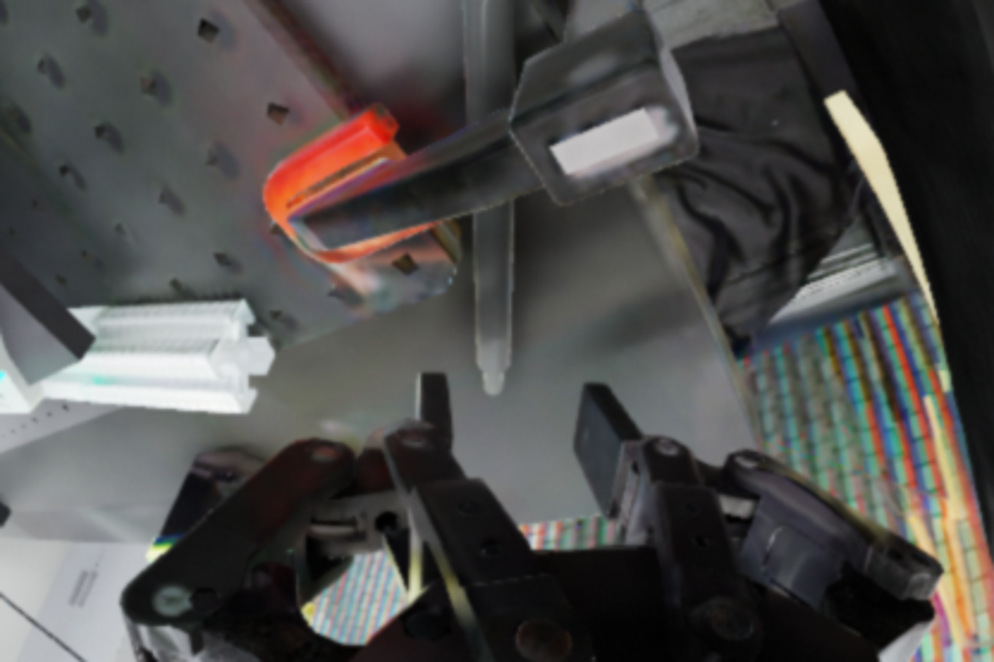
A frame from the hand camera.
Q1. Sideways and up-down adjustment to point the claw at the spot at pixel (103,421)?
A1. left 199 millimetres / down 71 millimetres

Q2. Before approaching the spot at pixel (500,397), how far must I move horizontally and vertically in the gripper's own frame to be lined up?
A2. right 4 millimetres / down 14 millimetres

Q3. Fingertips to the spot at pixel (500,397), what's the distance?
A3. 45 millimetres

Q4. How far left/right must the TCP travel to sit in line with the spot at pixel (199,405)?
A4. left 94 millimetres

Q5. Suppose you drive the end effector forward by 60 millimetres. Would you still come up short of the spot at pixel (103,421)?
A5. yes

